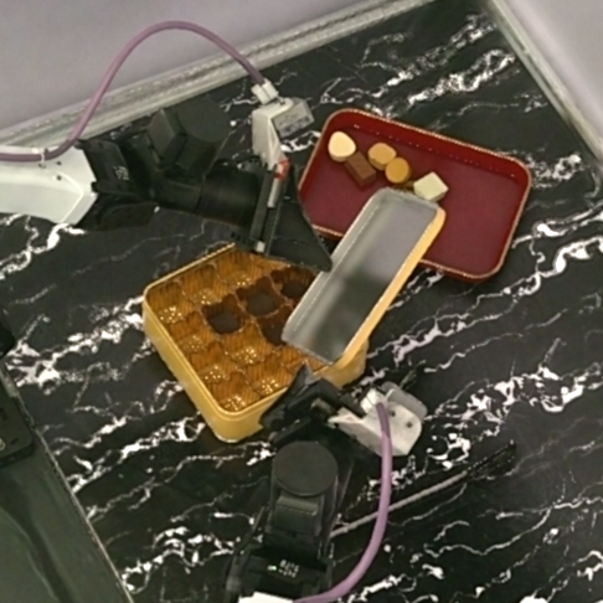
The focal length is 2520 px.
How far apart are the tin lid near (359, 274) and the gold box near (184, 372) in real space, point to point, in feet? 0.8 feet
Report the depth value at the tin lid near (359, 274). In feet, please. 8.2 feet
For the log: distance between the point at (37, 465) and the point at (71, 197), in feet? 1.1 feet
